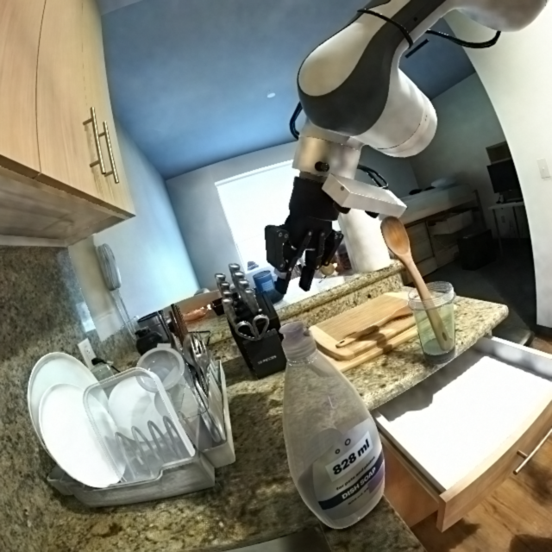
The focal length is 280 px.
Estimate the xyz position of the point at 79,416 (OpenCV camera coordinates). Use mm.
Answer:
(-372, 266, 387)

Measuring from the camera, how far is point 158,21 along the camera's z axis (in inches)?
42.06

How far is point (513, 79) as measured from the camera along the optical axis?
2.892 ft

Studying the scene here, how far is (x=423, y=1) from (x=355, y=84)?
10.6cm

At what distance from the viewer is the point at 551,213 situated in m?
1.029

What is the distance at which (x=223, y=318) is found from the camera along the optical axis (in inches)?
42.37

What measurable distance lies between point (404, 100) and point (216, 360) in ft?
2.311

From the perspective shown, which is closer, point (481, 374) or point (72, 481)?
point (72, 481)

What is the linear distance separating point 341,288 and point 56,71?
3.502 feet

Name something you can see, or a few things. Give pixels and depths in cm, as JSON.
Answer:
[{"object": "dish rack", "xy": [206, 447], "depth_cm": 35.8}, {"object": "blender cup", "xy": [441, 348], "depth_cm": 48.1}, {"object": "dish soap bottle", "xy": [337, 472], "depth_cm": 21.5}]

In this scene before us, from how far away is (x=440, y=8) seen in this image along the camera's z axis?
0.123 meters

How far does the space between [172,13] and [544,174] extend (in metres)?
2.390

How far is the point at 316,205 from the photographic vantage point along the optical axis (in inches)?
13.71

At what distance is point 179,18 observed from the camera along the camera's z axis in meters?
1.119

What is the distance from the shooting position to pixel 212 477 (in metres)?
0.363

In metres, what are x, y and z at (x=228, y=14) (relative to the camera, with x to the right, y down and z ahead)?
(-0.313, -1.710, 1.221)

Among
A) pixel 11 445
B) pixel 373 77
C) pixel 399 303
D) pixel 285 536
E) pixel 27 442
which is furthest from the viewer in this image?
pixel 399 303

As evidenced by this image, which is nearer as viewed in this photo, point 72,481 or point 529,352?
point 72,481
